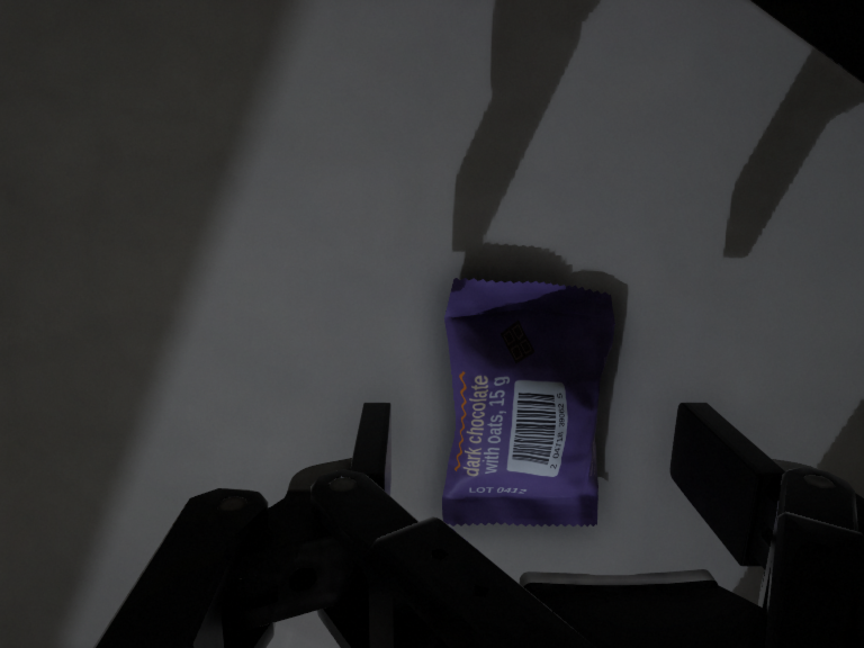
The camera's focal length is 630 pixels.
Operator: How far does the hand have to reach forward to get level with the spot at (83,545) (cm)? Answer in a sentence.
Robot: Along the tool axis, the spot at (83,545) sits beyond the tool tip by 2.4 centimeters.
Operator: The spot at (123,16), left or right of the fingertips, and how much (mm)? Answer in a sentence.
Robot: Measured sideways from the fingers, the position of the spot at (123,16) is 104 millimeters left.
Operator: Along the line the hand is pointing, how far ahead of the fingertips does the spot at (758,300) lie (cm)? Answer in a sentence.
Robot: Only counting the approach direction, the spot at (758,300) is forward of the fingertip plane by 2.4 centimeters.
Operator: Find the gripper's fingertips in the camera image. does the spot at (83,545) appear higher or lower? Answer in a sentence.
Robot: In the camera image, the spot at (83,545) appears lower than the gripper's fingertips.
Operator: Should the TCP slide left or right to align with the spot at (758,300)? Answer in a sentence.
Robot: The side of the gripper that the spot at (758,300) is on is the right.
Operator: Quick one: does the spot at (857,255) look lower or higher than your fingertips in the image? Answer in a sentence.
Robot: In the image, the spot at (857,255) appears higher than the fingertips.
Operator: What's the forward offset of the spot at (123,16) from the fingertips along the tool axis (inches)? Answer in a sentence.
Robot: Along the gripper's pointing direction, the spot at (123,16) lies ahead of the fingertips by 1.0 inches.
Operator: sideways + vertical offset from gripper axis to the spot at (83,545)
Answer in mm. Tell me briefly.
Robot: Move the gripper 137 millimeters left and 51 millimeters down.
